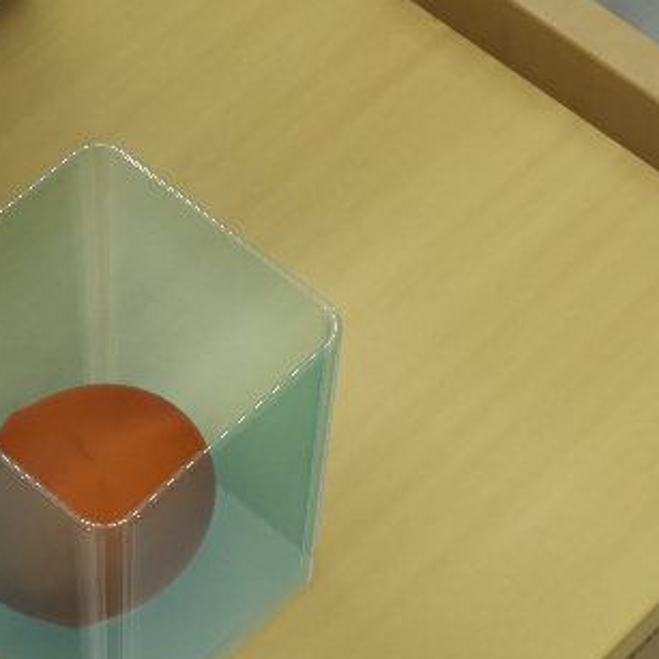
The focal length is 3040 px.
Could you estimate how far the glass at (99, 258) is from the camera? About 54.1 centimetres
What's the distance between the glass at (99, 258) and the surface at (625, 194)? About 12.6 centimetres
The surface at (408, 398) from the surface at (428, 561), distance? About 3.7 centimetres
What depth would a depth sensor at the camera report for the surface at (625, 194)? About 61.6 centimetres
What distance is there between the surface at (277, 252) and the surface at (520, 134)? About 5.9 centimetres
